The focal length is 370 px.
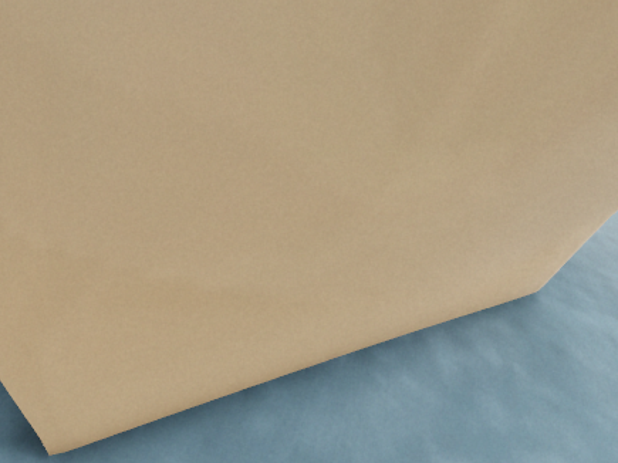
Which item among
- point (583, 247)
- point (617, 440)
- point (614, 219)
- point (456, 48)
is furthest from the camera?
point (614, 219)

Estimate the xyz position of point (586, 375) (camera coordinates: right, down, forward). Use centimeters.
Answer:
(12.5, 6.5, 16.3)

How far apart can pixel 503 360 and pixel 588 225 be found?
0.070 meters

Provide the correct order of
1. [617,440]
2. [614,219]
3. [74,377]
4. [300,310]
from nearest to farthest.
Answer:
[74,377] → [300,310] → [617,440] → [614,219]

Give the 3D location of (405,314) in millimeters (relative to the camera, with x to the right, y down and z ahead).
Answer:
(37, 32, 140)

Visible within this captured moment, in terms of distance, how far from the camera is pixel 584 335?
0.183 m

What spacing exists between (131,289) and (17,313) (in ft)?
0.060

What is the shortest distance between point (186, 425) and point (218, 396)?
12mm

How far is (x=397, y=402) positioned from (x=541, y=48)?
0.383ft

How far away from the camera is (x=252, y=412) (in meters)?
0.118

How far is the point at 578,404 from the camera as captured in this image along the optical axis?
5.94 inches

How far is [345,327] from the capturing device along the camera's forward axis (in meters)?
0.124

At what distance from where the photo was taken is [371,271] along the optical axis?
10.5cm

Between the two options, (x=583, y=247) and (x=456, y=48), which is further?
(x=583, y=247)

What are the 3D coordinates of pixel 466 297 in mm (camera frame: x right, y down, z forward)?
(68, 29, 157)

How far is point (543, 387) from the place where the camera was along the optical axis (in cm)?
15.3

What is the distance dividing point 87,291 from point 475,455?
0.132 meters

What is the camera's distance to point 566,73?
74 millimetres

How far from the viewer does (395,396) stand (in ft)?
0.440

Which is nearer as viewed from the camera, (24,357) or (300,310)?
(24,357)

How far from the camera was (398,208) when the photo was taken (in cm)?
8.8

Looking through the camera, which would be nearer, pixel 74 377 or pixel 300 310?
pixel 74 377
